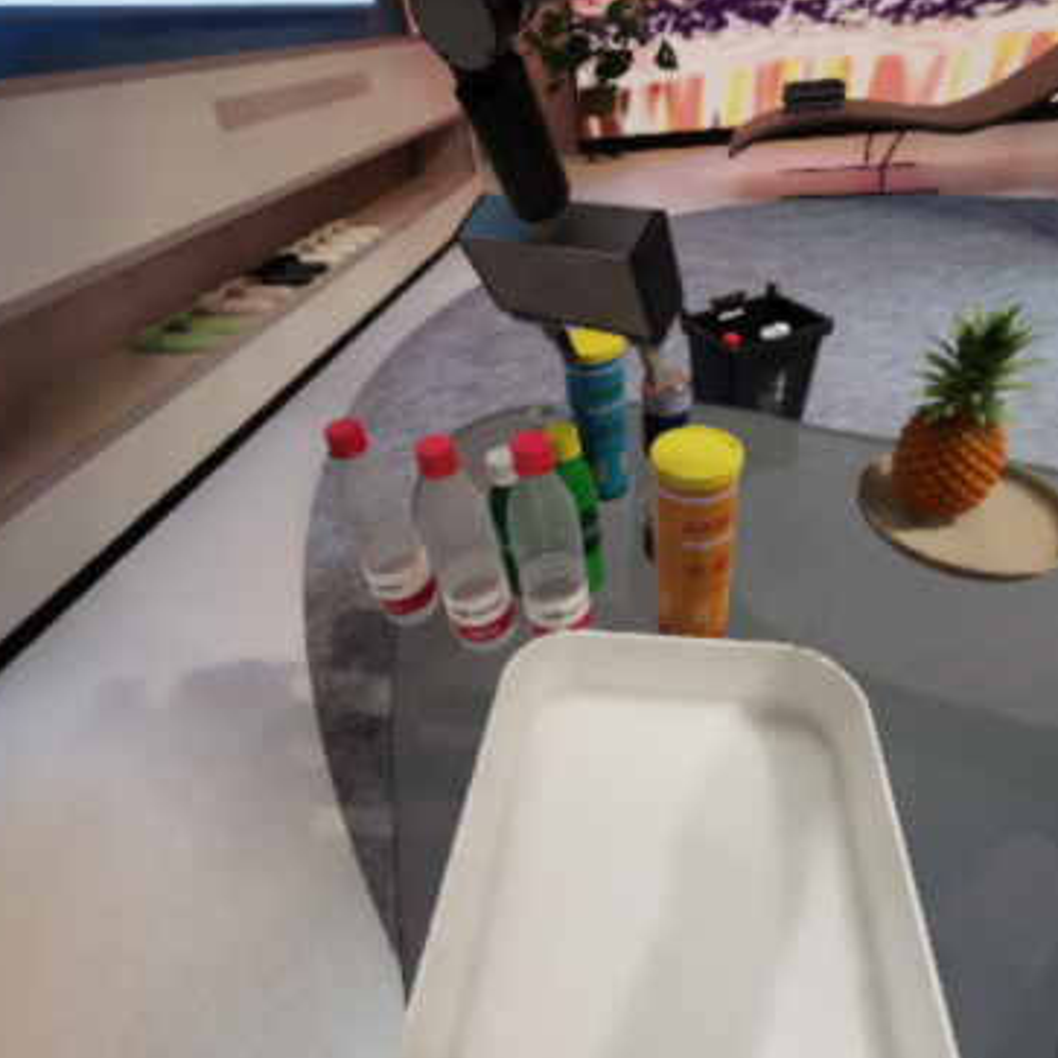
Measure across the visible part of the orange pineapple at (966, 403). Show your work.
Real span ≈ 20.4 cm
Edges: (921, 512), (1005, 309)
Apparent span = sqrt((1005 - 921)^2 + (512 - 309)^2) = 220 px
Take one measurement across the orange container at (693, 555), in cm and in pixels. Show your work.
Real span ≈ 6.3 cm
Edges: (652, 555), (731, 555)
Apparent span = 731 - 652 = 79 px
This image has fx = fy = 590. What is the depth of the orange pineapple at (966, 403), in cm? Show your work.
Distance = focal length * real span / apparent span = 590 * 20.4 / 220 = 54.7 cm
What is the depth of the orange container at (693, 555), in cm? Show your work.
Distance = focal length * real span / apparent span = 590 * 6.3 / 79 = 47.1 cm
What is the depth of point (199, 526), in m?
1.410
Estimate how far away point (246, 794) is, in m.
0.879
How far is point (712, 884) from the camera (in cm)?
39.2
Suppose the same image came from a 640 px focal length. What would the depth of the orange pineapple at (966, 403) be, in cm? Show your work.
Distance = focal length * real span / apparent span = 640 * 20.4 / 220 = 59.3 cm
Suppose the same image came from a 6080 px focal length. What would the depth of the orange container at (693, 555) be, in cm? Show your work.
Distance = focal length * real span / apparent span = 6080 * 6.3 / 79 = 484.9 cm
